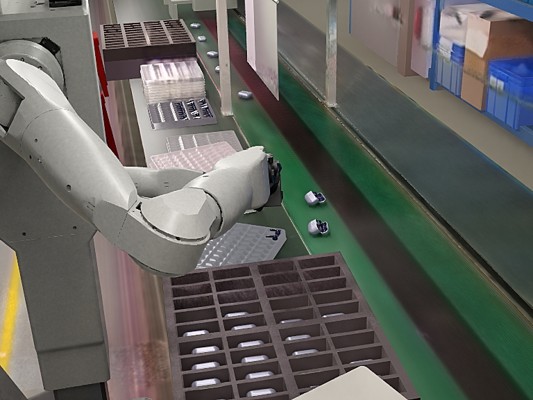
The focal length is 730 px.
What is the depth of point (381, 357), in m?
1.474
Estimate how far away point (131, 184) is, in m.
1.102
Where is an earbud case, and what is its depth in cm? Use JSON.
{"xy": [323, 228], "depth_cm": 206.0}
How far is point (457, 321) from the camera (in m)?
1.667
